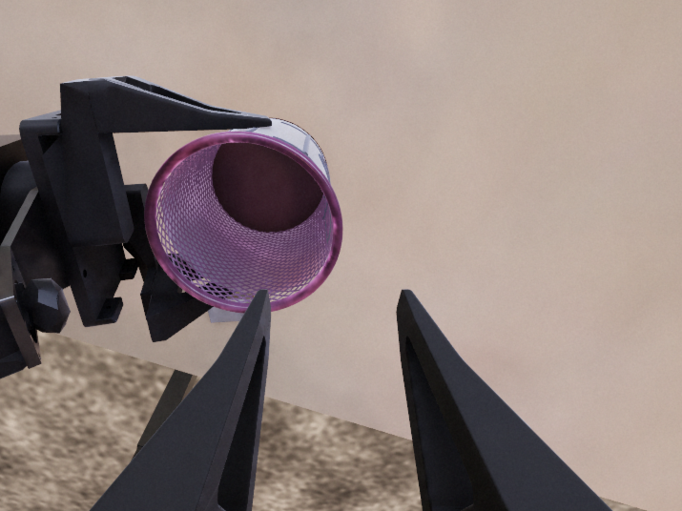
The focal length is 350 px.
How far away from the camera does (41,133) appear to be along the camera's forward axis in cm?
12.5

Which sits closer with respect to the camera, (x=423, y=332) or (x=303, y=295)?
(x=423, y=332)

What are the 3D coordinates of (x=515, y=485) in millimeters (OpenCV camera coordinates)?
(30, 40, 68)

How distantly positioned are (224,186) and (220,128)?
8.5 centimetres

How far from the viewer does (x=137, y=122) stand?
0.443 feet

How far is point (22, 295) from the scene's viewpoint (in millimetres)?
102

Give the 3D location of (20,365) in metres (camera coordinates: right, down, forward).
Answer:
(-0.094, 0.032, 0.099)

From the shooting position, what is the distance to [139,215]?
0.639ft

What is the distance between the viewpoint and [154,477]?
0.065m

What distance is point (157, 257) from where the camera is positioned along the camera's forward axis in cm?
15.8

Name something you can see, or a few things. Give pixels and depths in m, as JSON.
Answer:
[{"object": "purple mesh bin", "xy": [269, 177], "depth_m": 0.237}]

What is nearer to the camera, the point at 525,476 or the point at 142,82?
the point at 525,476

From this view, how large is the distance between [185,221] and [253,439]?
0.126m

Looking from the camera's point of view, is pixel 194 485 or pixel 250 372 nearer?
pixel 194 485

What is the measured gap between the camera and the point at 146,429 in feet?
2.382

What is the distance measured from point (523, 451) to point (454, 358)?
2.4 cm

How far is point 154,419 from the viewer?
0.746m

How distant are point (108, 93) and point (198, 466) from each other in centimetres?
13.4
